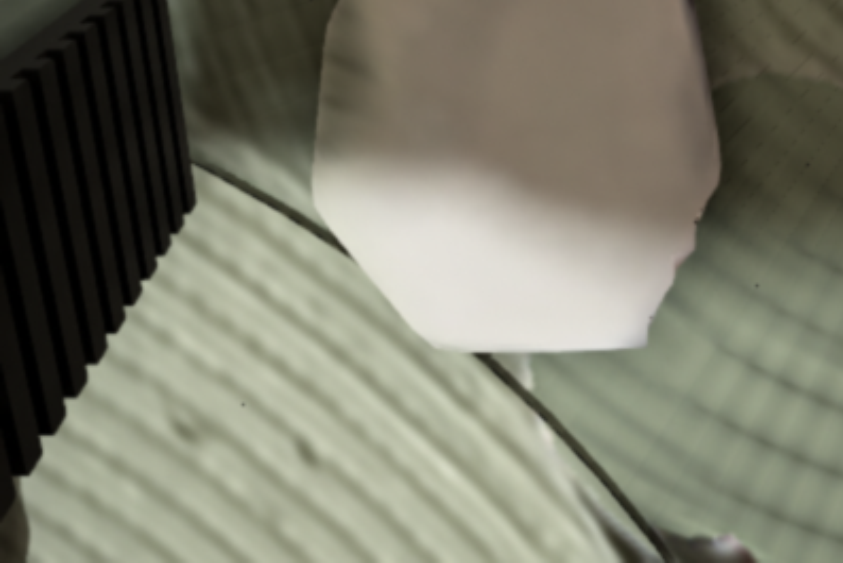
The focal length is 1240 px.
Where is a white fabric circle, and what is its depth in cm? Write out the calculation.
Position in the image: (449, 109)
Opposite edges: (314, 151), (719, 151)
Apparent size = 719 - 314 = 405 px
Physical size ≈ 4.7 cm
Distance = focal length × physical size / apparent size = 1240 × 4.7 / 405 = 14.4 cm
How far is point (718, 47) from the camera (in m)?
0.147
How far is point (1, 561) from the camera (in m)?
0.148
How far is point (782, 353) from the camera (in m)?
0.150
